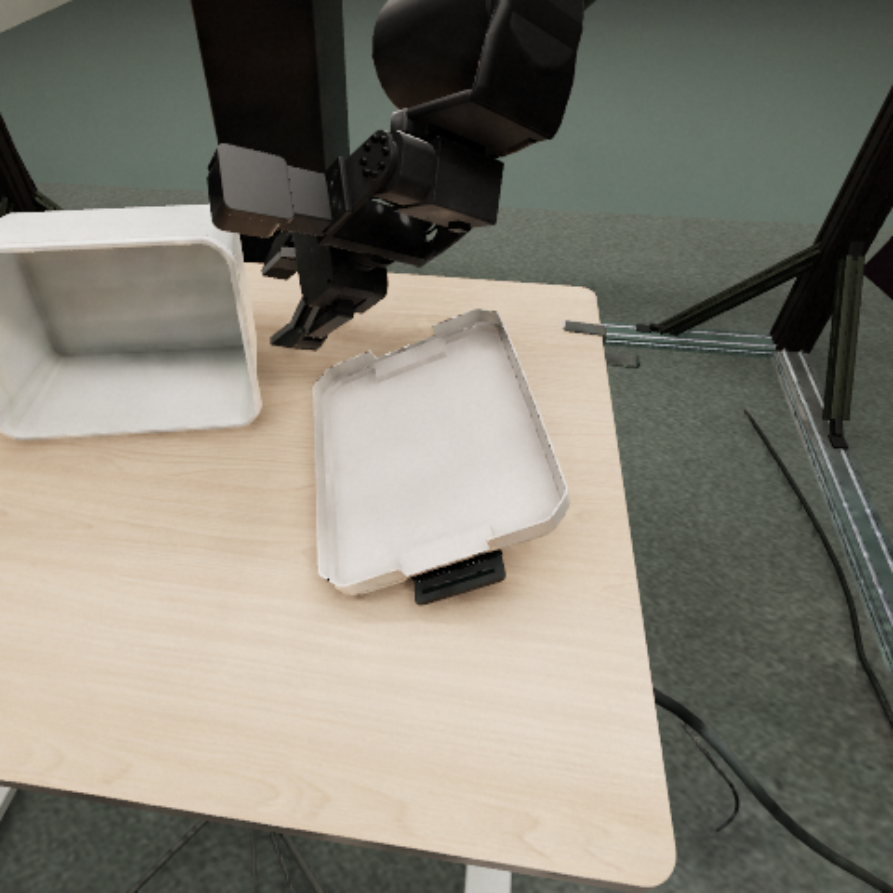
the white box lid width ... 189mm
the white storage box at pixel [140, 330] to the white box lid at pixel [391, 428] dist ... 294mm
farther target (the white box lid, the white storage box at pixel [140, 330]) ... the white storage box
